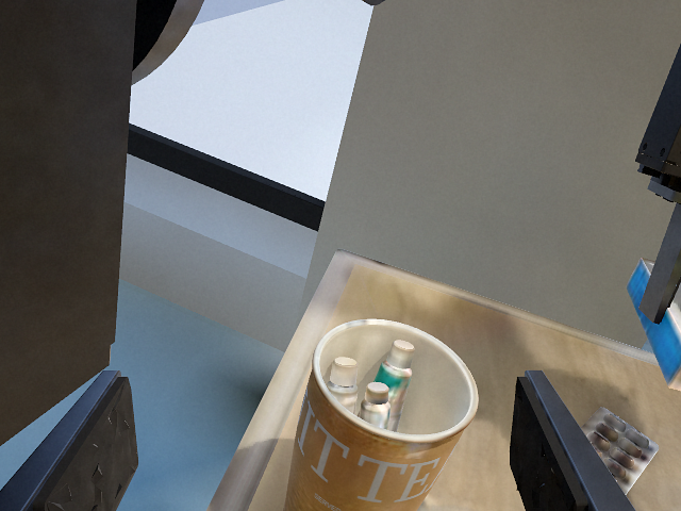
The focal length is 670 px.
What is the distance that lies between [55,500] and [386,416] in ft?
0.898

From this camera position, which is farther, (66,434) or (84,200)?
(84,200)

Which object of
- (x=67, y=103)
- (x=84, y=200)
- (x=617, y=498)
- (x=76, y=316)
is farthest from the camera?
(x=76, y=316)

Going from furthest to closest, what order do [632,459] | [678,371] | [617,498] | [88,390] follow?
[632,459] > [678,371] > [88,390] > [617,498]

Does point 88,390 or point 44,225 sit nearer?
point 88,390

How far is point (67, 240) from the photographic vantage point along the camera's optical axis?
0.199 m

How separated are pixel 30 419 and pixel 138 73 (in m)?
0.120

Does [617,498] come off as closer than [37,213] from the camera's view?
Yes

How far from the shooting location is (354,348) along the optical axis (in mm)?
392

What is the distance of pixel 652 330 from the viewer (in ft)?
1.380

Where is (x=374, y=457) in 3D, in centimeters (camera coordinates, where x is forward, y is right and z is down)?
(32.8, 1.6, 9.8)

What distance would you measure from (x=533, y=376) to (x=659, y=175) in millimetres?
309

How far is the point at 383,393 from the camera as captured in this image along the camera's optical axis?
1.220ft

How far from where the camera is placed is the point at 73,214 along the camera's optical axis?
0.196 meters

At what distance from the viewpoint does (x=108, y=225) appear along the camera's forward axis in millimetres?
213

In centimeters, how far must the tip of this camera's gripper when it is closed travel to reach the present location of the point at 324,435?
19.1

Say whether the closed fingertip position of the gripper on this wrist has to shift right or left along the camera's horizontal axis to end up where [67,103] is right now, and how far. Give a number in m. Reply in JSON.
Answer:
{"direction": "left", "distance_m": 0.067}

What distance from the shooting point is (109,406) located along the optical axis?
0.463 feet

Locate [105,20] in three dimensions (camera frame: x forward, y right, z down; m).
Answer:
(0.175, -0.061, -0.061)

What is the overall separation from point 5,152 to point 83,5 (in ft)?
0.133

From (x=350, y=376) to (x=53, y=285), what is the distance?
8.07 inches

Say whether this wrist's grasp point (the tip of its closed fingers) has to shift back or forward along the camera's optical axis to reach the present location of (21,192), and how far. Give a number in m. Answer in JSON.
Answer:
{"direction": "forward", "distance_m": 0.018}

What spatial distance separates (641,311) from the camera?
442 mm

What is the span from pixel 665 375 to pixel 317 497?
21.5cm

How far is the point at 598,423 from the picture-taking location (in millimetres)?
547

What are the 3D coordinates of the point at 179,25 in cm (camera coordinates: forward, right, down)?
(21.7, -5.2, -7.4)

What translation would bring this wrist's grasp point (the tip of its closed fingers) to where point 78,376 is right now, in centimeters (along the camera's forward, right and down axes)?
(7.9, -8.7, 0.4)
